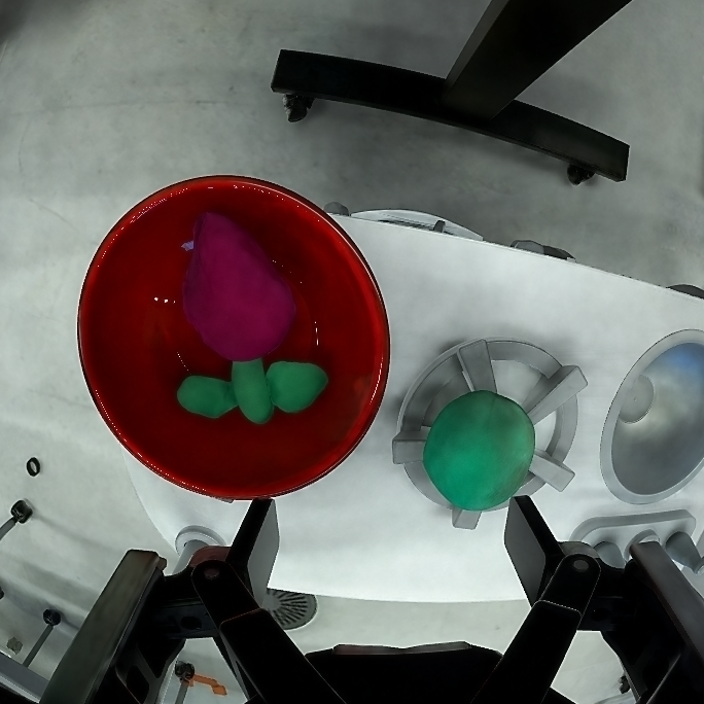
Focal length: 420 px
| forward reach from fingertips to the pink beet toy at (250, 328) | 5.3 centimeters |
| the grey sink basin at (669, 452) axial distance ahead of gripper | 17.6 centimeters |
| fingertip distance (the green ball at (492, 448)) | 7.1 centimeters |
